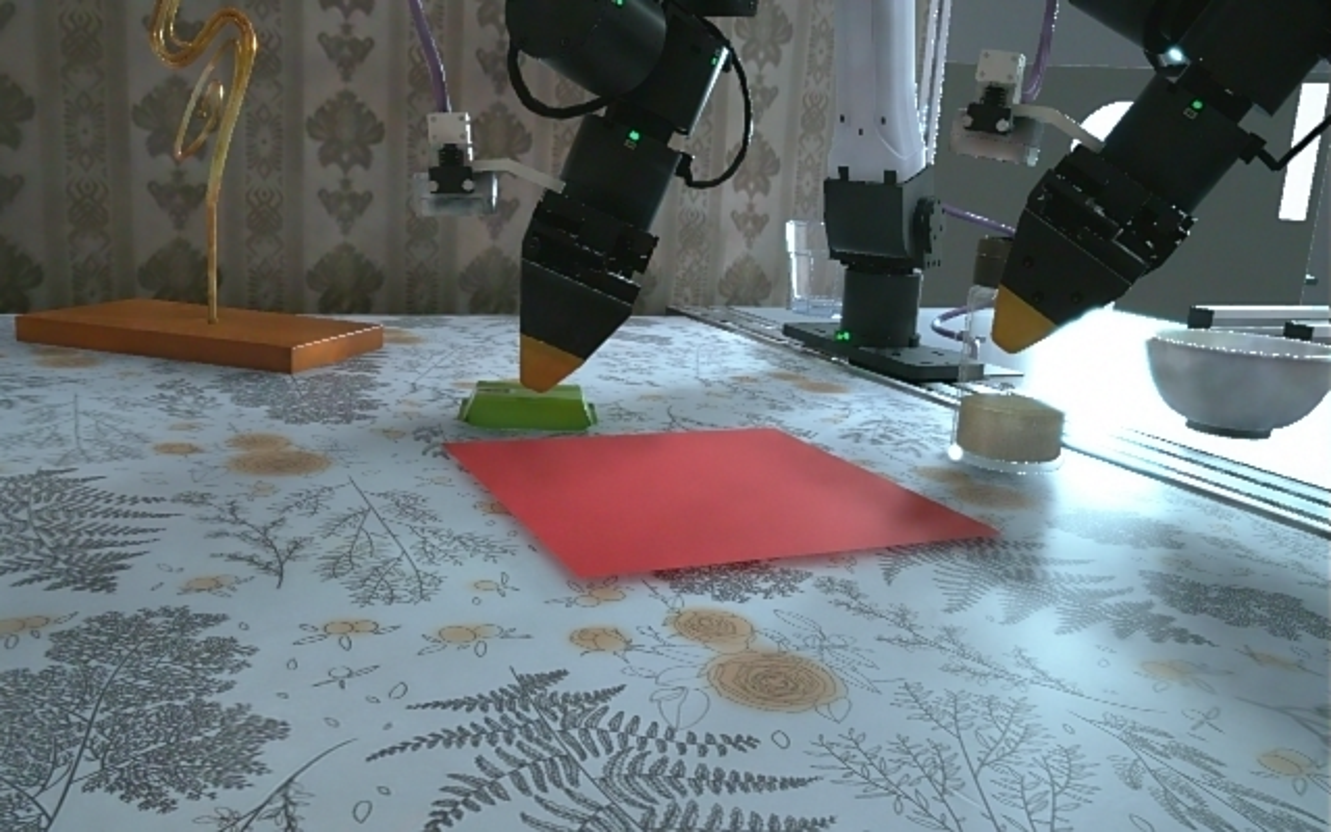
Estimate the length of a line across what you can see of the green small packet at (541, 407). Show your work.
True size ≈ 7.7 cm
Edges: (461, 403), (594, 410)
Apparent size = √((594 - 461)² + (410 - 403)²) = 133 px
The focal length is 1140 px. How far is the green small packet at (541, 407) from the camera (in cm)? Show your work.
Depth = focal length · true size / apparent size = 1140 · 7.7 / 133 = 66.0 cm
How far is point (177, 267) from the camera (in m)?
1.00
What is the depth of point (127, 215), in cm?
97.9
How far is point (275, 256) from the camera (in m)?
1.04
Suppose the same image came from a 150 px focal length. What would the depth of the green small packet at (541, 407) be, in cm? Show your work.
Depth = focal length · true size / apparent size = 150 · 7.7 / 133 = 8.7 cm
